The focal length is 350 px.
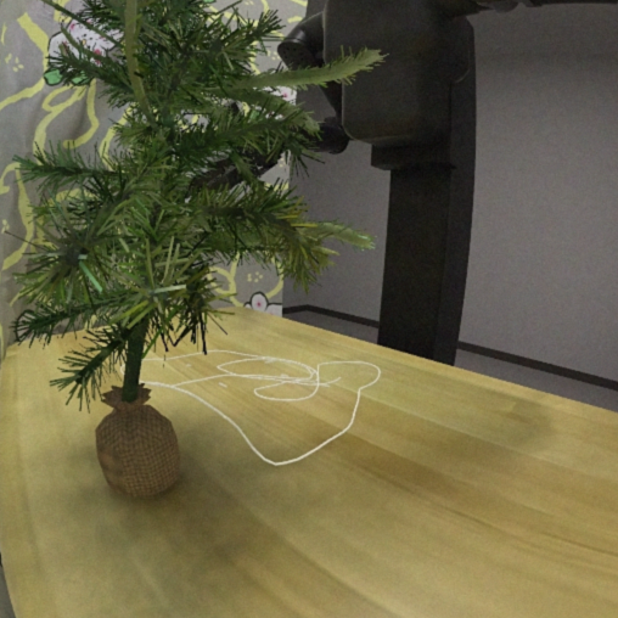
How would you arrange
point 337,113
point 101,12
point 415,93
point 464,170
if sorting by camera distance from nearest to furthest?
point 101,12 < point 415,93 < point 464,170 < point 337,113

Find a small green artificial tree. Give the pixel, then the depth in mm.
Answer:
(123, 460), 203 mm

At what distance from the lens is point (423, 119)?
52.4cm

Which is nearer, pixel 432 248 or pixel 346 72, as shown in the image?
pixel 346 72

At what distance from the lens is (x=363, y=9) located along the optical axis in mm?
488

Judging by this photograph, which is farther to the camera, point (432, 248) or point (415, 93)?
point (432, 248)

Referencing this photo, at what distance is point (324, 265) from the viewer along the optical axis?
0.847ft

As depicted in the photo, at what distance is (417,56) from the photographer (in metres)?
0.48

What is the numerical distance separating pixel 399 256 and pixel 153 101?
643 millimetres

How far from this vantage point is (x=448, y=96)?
0.57 meters

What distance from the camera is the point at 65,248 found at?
0.08 meters

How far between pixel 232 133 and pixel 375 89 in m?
0.48

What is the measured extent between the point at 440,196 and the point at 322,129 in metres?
0.34

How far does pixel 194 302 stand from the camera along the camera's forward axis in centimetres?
13.5

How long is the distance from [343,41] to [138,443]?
0.71m

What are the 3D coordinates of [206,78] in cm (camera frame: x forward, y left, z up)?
(15.4, 5.7, 12.3)

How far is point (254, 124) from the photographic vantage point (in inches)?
7.40

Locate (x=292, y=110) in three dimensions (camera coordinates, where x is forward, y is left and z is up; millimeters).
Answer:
(208, 13, 132)
